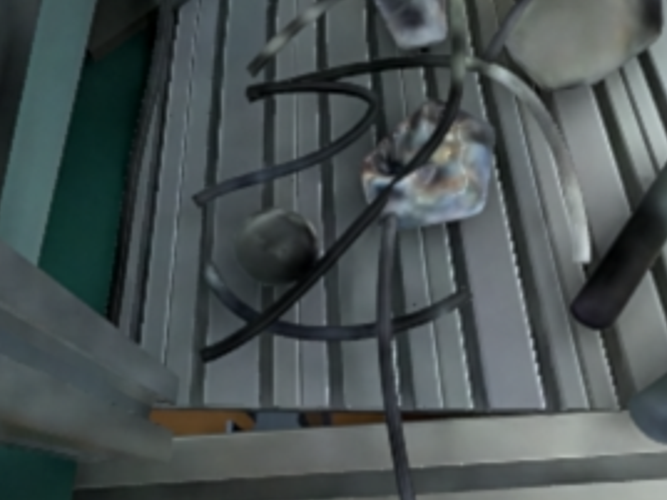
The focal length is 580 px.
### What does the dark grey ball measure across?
3.0 cm

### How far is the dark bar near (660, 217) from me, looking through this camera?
22.5 cm

